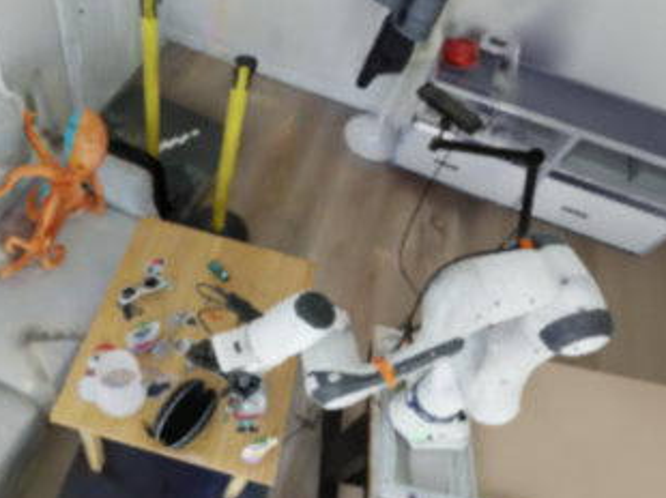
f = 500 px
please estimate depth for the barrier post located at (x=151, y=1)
1.94 m
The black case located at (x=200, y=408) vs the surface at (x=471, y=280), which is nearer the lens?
the surface at (x=471, y=280)
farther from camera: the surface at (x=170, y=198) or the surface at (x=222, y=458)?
the surface at (x=170, y=198)
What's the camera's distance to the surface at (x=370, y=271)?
2.69 m
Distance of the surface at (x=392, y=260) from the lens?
2.78 m
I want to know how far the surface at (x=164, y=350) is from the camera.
1.12 m
